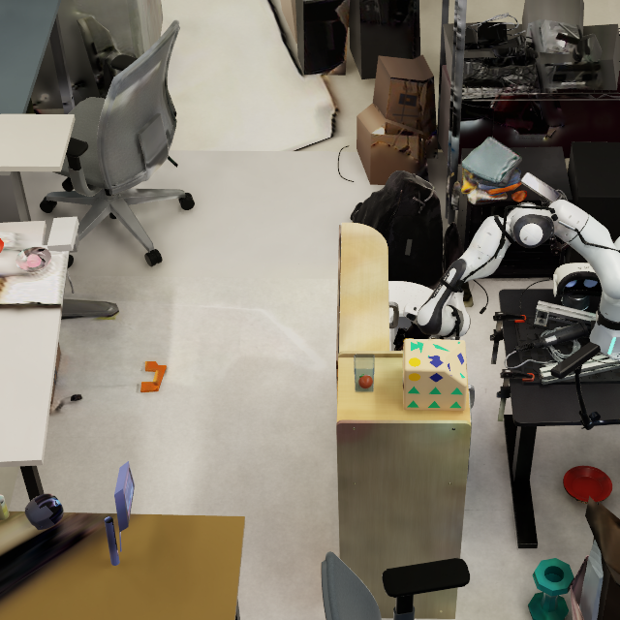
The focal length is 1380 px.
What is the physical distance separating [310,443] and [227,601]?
5.236 feet

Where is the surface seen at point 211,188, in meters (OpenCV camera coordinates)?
(-0.447, -0.552, 6.275)

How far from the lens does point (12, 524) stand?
12.641 feet

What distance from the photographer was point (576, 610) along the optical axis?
4399mm

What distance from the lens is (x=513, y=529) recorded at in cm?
491.1

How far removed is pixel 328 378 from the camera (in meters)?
5.443

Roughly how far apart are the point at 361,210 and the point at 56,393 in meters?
1.490

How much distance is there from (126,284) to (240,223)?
0.600 m

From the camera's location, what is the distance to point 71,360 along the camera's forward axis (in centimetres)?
555.0

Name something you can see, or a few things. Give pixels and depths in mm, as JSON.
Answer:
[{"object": "folded cloths", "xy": [487, 170], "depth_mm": 5454}, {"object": "teal spool-shaped stand", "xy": [557, 580], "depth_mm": 4577}, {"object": "desk chair", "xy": [136, 118], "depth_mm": 5513}, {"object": "red plate", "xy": [585, 476], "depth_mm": 5042}, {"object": "beige patterned block", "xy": [443, 385], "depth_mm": 3905}]

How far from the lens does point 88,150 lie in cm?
571.9

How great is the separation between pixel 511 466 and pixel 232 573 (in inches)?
65.06

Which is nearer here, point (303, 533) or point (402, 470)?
point (402, 470)

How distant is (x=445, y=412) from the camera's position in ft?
13.085

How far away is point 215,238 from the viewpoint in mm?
6036

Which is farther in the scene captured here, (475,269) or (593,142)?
(593,142)

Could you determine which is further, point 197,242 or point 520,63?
point 197,242

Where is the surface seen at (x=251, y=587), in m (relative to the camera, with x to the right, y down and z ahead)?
(-0.203, 0.959, 4.774)
